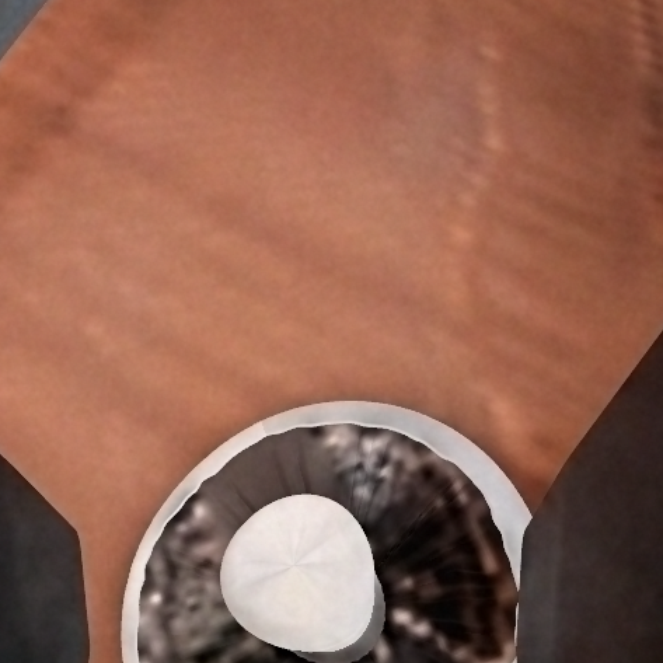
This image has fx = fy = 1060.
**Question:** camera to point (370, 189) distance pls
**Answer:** ~147 mm.

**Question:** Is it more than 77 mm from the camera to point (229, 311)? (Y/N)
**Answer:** Y.

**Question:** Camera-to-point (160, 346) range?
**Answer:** ~139 mm.

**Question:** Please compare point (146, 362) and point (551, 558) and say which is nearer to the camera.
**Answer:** Point (551, 558).

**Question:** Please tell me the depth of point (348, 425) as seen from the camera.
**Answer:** ~115 mm.

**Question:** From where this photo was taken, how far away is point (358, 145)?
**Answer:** ~150 mm.

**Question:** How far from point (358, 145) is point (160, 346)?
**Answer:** ~40 mm.

